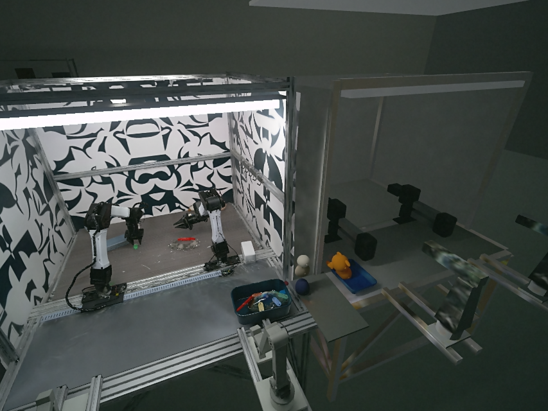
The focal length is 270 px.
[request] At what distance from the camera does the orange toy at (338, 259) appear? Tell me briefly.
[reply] 4.7 ft from the camera.
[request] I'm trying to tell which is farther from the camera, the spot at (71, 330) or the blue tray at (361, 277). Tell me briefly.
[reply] The blue tray at (361, 277) is farther.
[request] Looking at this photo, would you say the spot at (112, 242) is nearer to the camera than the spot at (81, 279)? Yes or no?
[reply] No
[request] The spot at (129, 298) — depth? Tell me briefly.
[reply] I'd say 4.4 ft.
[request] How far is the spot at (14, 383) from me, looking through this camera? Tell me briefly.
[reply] 3.2 ft from the camera.
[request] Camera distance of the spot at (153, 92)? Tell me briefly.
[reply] 2.8 ft from the camera.
